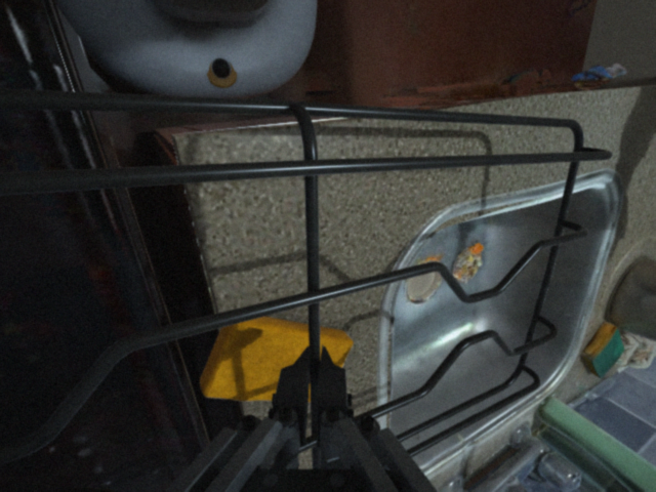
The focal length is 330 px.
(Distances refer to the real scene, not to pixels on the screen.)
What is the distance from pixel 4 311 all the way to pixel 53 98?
16.8 cm

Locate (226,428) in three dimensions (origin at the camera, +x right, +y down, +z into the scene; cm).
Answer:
(-3.4, 6.1, 10.9)

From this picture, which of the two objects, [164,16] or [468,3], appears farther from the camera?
[468,3]

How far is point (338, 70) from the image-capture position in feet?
3.720

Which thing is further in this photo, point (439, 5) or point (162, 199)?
point (439, 5)

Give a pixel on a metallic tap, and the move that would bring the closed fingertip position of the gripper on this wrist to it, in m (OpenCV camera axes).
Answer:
[531, 458], offset (0.335, 0.283, 0.335)

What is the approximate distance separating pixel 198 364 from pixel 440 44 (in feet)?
4.652

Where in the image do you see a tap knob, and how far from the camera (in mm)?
[554,467], 508 mm

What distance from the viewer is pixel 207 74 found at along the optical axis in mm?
732

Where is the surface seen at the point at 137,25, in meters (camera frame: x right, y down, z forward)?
(-0.375, -0.436, 0.648)

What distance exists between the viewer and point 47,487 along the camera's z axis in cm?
24.6

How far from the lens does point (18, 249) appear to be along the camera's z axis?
0.631 ft

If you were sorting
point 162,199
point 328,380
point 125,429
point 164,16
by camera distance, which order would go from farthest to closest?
1. point 162,199
2. point 164,16
3. point 125,429
4. point 328,380

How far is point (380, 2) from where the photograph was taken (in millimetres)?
1126

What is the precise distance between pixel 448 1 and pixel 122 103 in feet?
5.014

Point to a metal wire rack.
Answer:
(24, 100)

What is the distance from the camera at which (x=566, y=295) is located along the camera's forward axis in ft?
1.807

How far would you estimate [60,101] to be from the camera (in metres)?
0.106

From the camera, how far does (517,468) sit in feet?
1.696

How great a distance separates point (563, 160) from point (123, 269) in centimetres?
28.3
